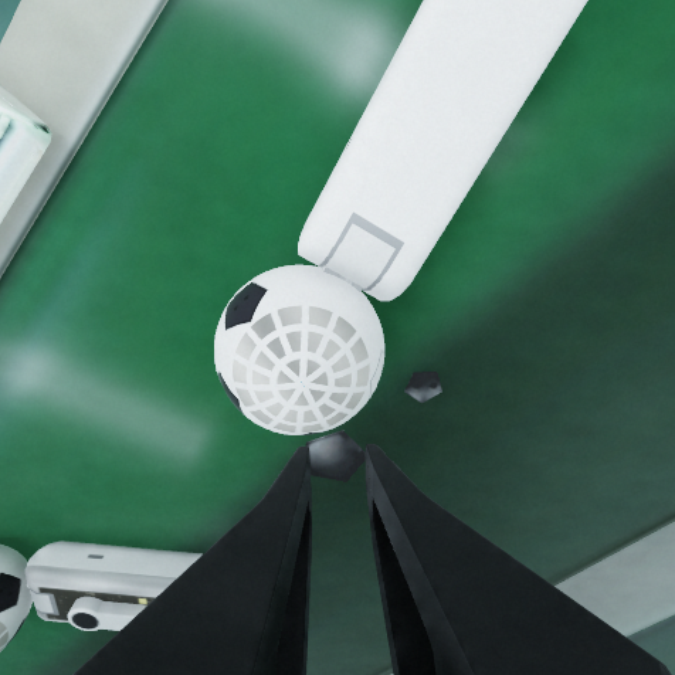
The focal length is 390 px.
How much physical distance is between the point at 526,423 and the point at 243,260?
0.165 m

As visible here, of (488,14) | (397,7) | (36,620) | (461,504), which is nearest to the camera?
(488,14)

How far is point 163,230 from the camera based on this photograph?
0.159m

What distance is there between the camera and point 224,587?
51 millimetres

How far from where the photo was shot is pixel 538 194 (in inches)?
6.40

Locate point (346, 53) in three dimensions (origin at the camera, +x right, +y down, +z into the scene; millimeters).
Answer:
(2, -100, 138)

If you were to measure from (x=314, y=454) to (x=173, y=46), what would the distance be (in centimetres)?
14.7

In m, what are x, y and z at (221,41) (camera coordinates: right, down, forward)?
(-0.041, -0.104, 0.134)

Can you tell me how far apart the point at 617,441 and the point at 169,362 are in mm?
236

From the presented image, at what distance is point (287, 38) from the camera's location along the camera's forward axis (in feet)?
0.444

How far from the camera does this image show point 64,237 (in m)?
0.157

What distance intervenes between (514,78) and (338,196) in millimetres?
60

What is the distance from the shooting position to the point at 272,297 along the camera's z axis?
123 millimetres

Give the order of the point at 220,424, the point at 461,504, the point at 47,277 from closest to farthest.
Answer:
the point at 47,277
the point at 220,424
the point at 461,504

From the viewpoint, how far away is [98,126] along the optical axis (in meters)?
0.142

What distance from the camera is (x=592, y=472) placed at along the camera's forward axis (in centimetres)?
22.6

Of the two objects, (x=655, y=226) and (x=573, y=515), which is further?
(x=573, y=515)

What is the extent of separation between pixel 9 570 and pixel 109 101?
249mm

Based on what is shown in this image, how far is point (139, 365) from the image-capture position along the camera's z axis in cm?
18.4

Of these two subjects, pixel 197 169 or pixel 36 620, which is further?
pixel 36 620

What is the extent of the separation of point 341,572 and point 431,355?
0.533 ft

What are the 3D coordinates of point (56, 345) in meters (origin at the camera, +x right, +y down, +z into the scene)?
(-0.136, 0.004, 0.177)

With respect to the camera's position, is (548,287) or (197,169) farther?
(548,287)
